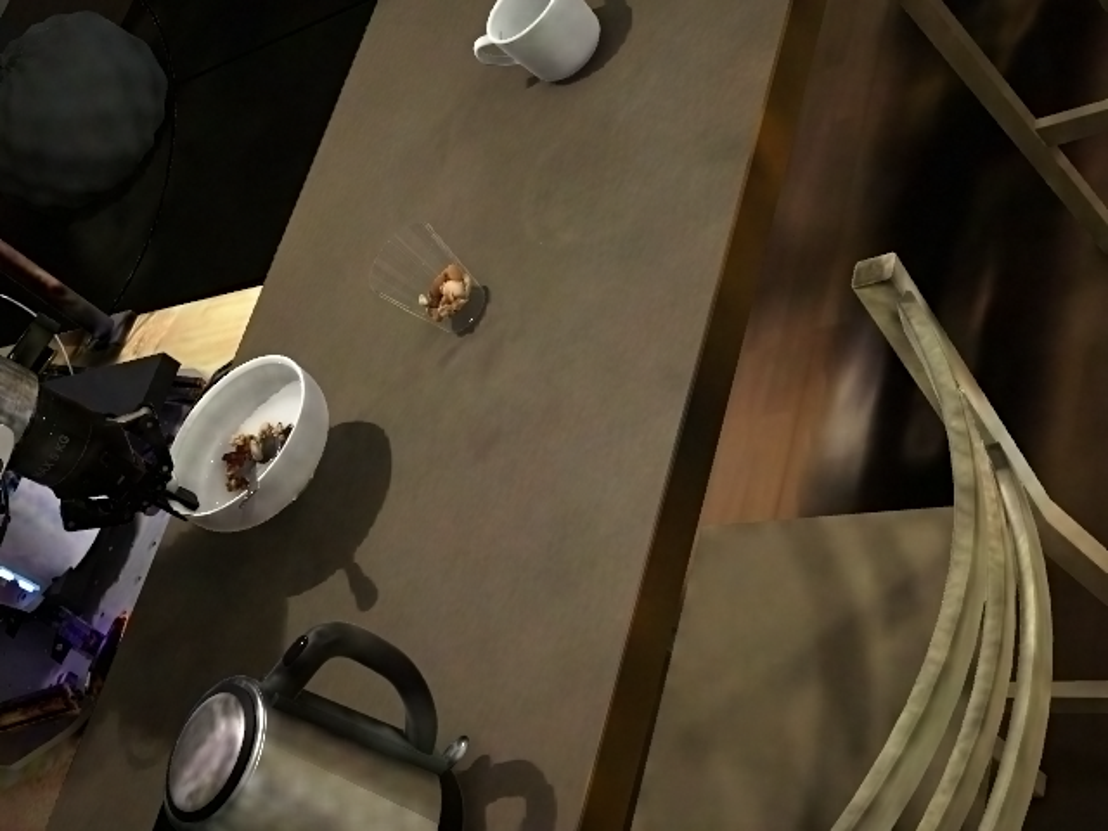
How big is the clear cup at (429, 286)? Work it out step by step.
True size ≈ 10.3 cm
Edges: (385, 242), (468, 325)
Size in the image = √((468 - 385)² + (325 - 242)²) = 117 px
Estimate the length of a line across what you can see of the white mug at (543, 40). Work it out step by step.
True size ≈ 11.7 cm
Edges: (476, 40), (598, 40)
Size in the image = 598 - 476 = 122 px
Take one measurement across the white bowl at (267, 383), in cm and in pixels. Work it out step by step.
True size ≈ 15.9 cm
Edges: (181, 515), (314, 382)
Size in the image = √((314 - 181)² + (515 - 382)²) = 188 px
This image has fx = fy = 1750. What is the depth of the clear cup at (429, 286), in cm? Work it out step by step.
Distance from the camera = focal length · true size / size in the image = 1750 · 10.3 / 117 = 154.1 cm
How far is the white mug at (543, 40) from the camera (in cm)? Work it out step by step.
Distance from the camera = focal length · true size / size in the image = 1750 · 11.7 / 122 = 167.8 cm
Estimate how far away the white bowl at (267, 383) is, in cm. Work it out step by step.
Distance from the camera = focal length · true size / size in the image = 1750 · 15.9 / 188 = 148.0 cm
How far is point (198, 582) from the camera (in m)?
1.609
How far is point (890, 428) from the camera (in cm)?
241.6
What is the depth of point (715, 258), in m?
1.355
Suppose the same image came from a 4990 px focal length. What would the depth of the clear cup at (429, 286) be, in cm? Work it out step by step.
Distance from the camera = focal length · true size / size in the image = 4990 · 10.3 / 117 = 439.3 cm
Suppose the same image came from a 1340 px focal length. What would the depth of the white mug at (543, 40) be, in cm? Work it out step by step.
Distance from the camera = focal length · true size / size in the image = 1340 · 11.7 / 122 = 128.5 cm
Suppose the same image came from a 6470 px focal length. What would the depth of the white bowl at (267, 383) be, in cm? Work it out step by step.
Distance from the camera = focal length · true size / size in the image = 6470 · 15.9 / 188 = 547.2 cm
